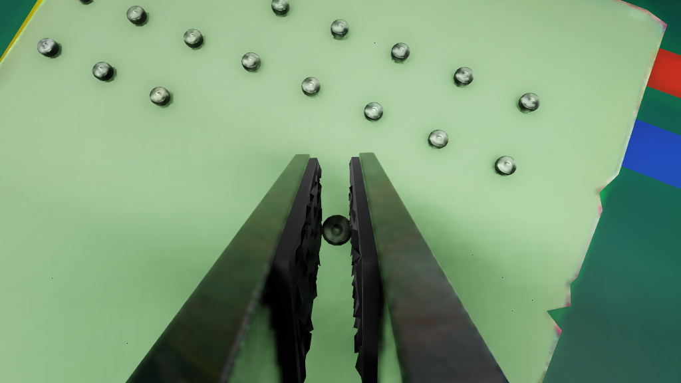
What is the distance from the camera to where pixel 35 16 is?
16.8cm

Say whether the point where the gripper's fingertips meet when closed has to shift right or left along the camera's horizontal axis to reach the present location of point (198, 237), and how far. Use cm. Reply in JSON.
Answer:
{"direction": "left", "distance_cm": 6.0}

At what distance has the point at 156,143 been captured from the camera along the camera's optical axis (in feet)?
0.508

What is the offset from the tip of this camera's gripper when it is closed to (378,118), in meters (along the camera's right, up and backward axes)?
(0.018, 0.034, -0.058)

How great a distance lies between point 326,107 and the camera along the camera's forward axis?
0.512ft

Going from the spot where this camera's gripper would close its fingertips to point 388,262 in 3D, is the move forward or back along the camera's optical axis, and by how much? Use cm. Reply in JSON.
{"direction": "back", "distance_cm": 5.4}

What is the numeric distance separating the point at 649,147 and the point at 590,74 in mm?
42

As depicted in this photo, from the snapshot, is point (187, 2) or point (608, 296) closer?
point (608, 296)

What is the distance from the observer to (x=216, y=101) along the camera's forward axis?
0.518 feet

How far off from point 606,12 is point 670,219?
99mm

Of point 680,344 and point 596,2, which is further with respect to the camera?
point 596,2

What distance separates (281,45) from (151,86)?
6.4cm

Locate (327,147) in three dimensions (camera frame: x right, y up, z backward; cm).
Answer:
(-0.6, 2.0, -15.3)

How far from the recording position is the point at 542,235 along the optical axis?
0.144m

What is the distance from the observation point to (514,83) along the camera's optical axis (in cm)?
15.6

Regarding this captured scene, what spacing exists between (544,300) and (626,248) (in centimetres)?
4.4

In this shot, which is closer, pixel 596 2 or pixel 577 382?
pixel 577 382

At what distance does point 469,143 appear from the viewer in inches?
5.97

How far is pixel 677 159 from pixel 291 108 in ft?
0.574

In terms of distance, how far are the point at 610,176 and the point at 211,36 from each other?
0.194 m

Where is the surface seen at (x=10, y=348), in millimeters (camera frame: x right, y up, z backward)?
(-137, -65, -141)

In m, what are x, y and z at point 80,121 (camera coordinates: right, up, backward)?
(-0.121, 0.033, -0.158)

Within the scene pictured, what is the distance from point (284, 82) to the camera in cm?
15.9

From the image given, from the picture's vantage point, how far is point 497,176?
14.9cm

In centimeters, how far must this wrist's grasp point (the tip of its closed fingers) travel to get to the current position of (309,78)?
8.2
